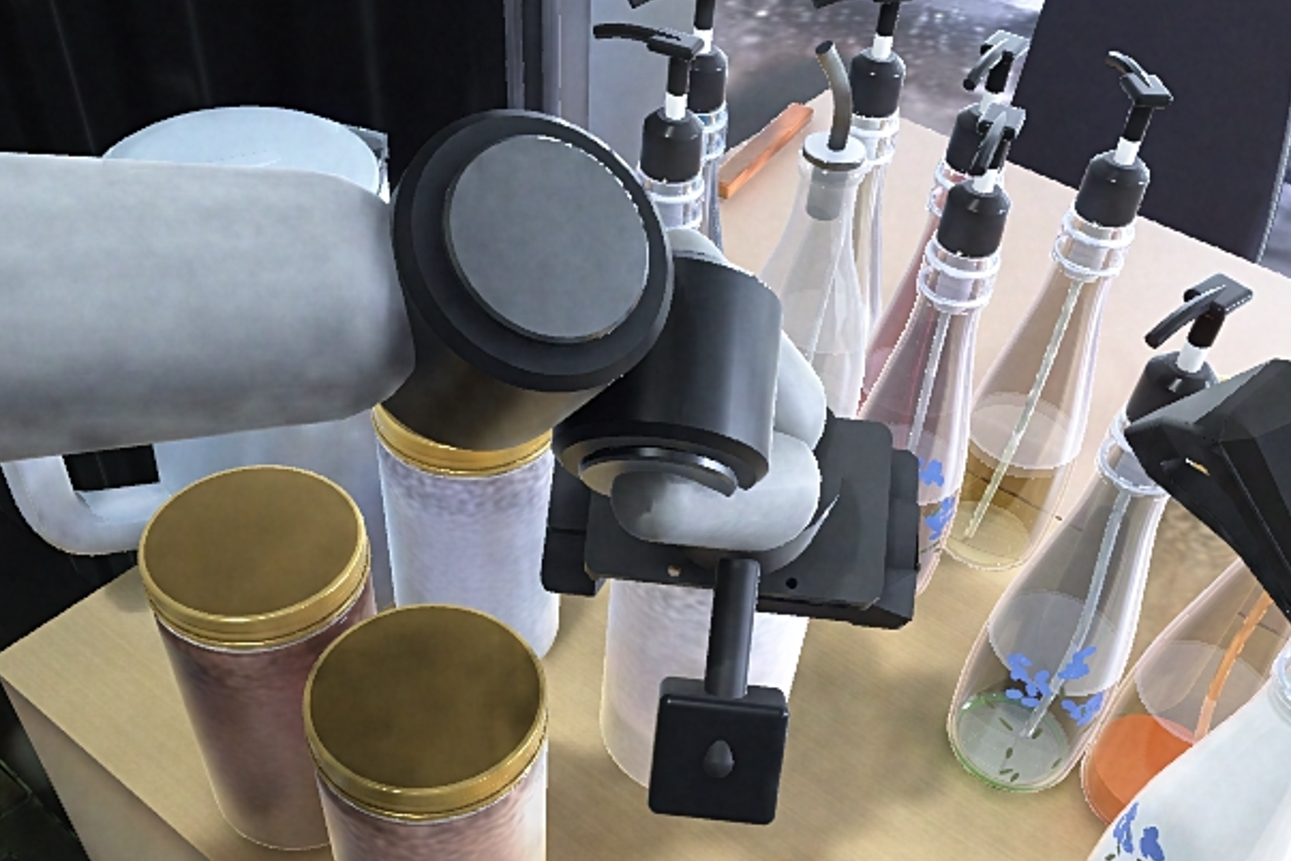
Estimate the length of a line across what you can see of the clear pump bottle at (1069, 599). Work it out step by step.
True span ≈ 5.7 cm
Edges: (1019, 574), (1134, 631)
Span in pixels = √((1134 − 1019)² + (631 − 574)²) = 128 px
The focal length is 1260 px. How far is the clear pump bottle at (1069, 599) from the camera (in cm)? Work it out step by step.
Distance from the camera = focal length × true span ÷ span in pixels = 1260 × 5.7 ÷ 128 = 56.1 cm
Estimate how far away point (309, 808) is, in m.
0.579
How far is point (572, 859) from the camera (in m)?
0.614
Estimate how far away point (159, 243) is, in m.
0.234
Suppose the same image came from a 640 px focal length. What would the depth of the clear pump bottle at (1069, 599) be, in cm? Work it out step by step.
Distance from the camera = focal length × true span ÷ span in pixels = 640 × 5.7 ÷ 128 = 28.5 cm
